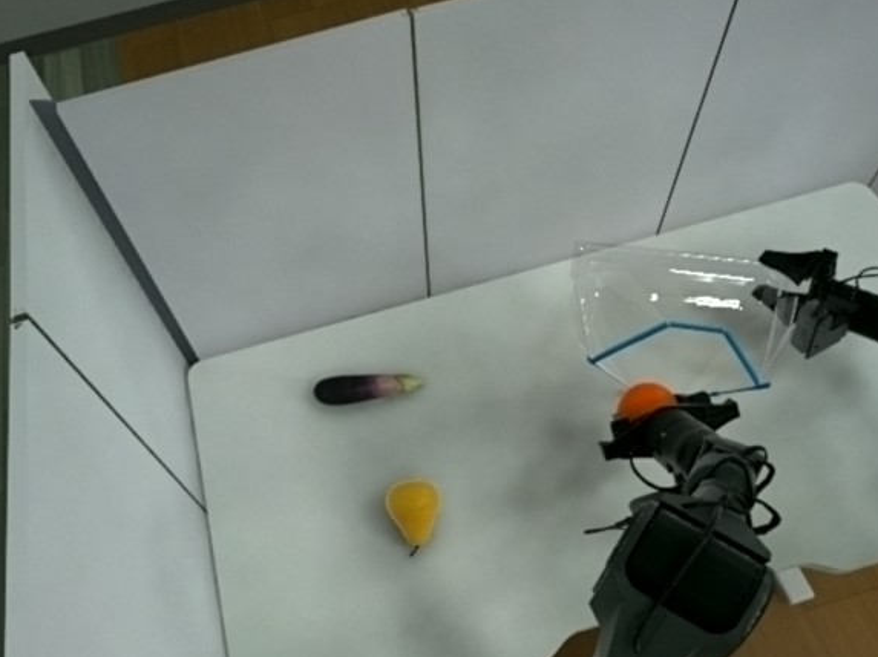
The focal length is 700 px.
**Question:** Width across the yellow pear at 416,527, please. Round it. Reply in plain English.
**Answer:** A gripper closing on the yellow pear at 416,527 needs an opening of about 6cm.

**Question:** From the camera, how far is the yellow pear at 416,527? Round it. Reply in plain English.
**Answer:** The yellow pear at 416,527 appears at a camera distance of 93cm.

